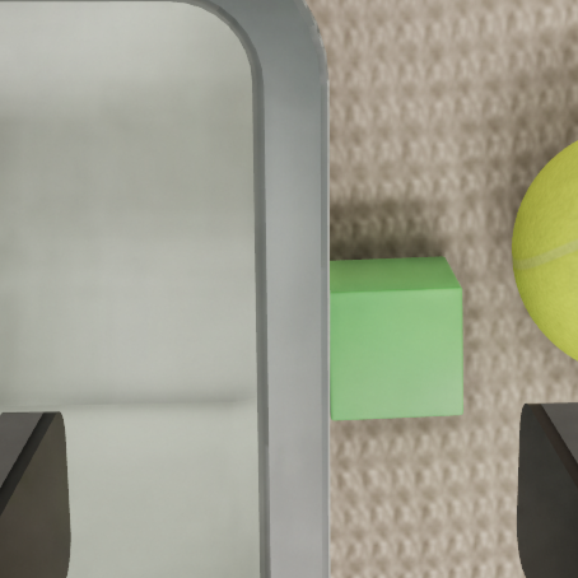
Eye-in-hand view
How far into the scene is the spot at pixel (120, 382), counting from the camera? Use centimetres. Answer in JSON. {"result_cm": 35.9}
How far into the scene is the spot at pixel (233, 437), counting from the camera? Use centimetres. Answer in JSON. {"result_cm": 33.5}
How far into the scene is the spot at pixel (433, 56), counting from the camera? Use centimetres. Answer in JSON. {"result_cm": 33.9}
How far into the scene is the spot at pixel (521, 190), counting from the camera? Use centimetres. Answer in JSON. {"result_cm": 34.9}
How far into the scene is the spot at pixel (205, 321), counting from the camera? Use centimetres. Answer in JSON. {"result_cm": 35.5}
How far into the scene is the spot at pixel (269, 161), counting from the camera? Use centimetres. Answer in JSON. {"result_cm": 18.6}
